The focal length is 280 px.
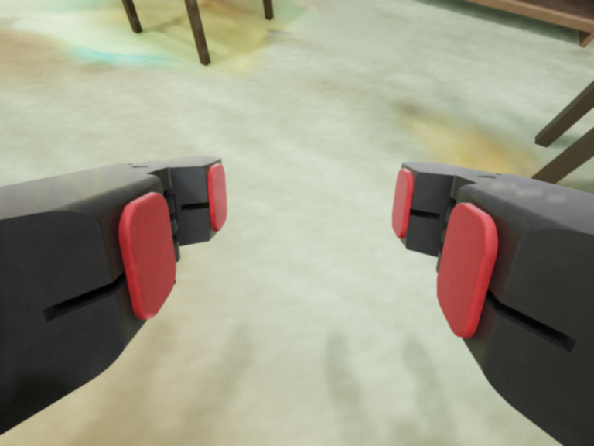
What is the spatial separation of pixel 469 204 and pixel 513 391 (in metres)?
0.045

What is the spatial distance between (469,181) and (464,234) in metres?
0.031

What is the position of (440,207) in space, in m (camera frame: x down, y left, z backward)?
(-0.007, -0.063, -0.122)

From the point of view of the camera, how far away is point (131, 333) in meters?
0.073

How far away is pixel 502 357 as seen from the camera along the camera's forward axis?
0.061 m

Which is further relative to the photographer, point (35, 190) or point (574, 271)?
point (35, 190)

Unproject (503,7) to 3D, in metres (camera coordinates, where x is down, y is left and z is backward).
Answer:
(-0.823, -0.788, -1.059)

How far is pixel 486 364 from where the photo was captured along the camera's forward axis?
0.211ft

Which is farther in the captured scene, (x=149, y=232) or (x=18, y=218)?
(x=149, y=232)

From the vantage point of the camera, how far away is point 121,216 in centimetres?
6.8

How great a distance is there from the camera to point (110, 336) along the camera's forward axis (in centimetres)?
6.7

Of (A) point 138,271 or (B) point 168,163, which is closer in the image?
(A) point 138,271

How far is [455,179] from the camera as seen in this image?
105 mm

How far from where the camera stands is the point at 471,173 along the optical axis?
0.360 ft

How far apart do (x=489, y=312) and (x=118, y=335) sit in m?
0.088

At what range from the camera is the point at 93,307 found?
62 mm
